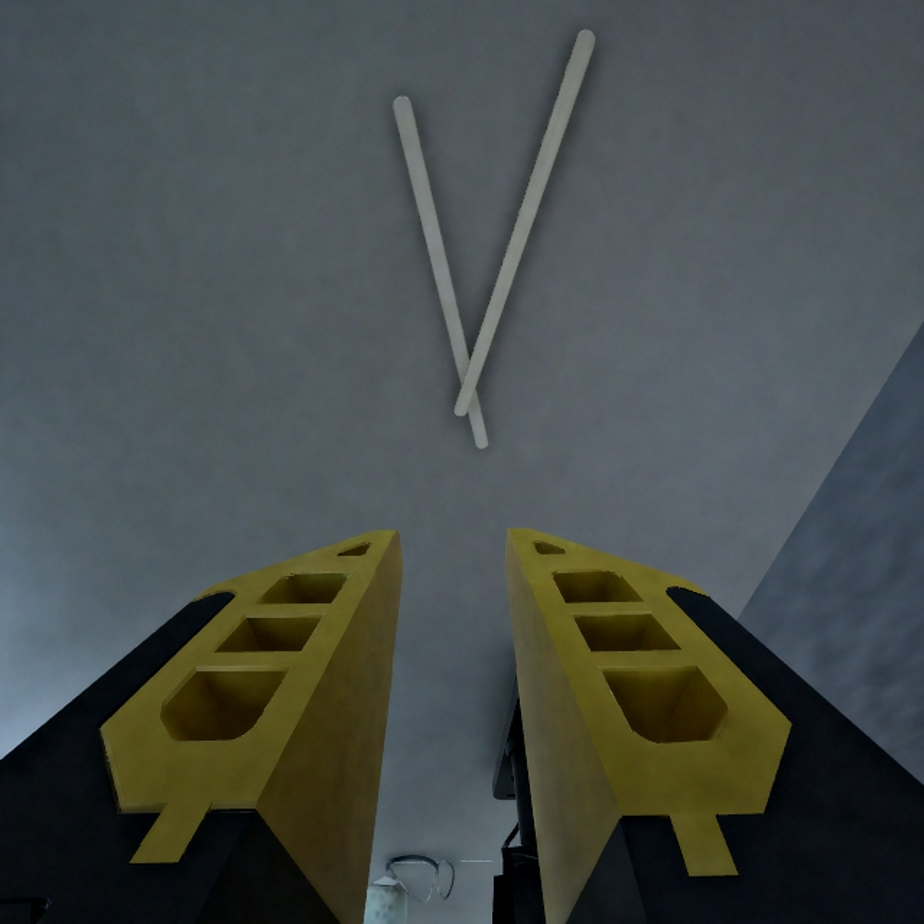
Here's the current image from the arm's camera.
The spot at (796, 205) lies ahead of the gripper tips, along the gripper axis, by 12 centimeters.
Compared with the fingertips, the spot at (796, 205) sits off to the side by 13 centimeters to the right.
Seen from the wrist camera, the spot at (348, 260) is offset from the fingertips by 4 centimeters to the left.
Relative to the end effector, the wooden stick at (490, 318) falls on the right.
